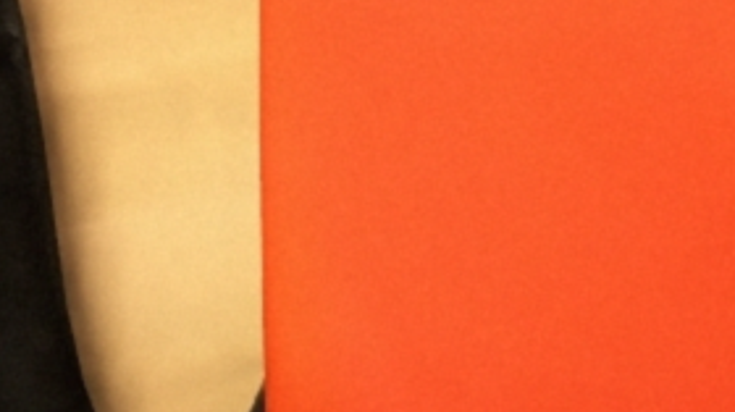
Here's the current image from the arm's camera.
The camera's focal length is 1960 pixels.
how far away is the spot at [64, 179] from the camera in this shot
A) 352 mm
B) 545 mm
A

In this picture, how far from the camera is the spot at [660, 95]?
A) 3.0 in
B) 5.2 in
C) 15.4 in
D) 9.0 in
B

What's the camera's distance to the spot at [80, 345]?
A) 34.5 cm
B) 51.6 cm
A

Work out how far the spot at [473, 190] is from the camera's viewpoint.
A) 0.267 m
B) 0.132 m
B

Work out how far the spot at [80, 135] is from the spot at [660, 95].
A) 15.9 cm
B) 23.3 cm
B

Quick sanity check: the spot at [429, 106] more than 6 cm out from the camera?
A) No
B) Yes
B

